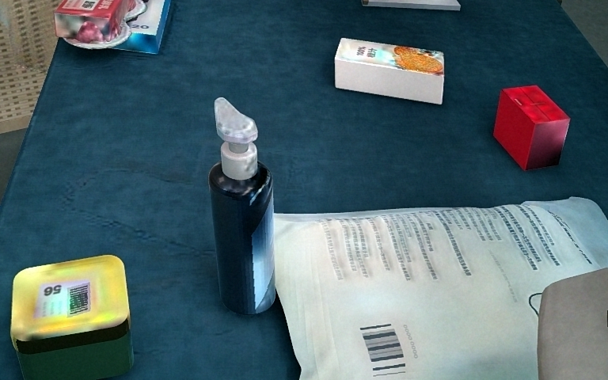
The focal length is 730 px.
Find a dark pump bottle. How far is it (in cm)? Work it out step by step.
Position in the image: (245, 267)
Opposite edges: (214, 238), (273, 236)
Size in pixels = √((273 - 214)² + (238 - 236)²) = 59 px
Actual size ≈ 4.4 cm
Distance from the camera = focal length × actual size / size in pixels = 730 × 4.4 / 59 = 54.4 cm
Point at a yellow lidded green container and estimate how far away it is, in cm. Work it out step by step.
Position in the image: (117, 356)
Opposite edges: (21, 371), (132, 350)
Size in pixels = √((132 - 21)² + (371 - 350)²) = 113 px
Actual size ≈ 7.6 cm
Distance from the camera = focal length × actual size / size in pixels = 730 × 7.6 / 113 = 49.1 cm
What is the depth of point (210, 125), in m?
0.793
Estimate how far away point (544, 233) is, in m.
0.630
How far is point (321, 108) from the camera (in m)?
0.836
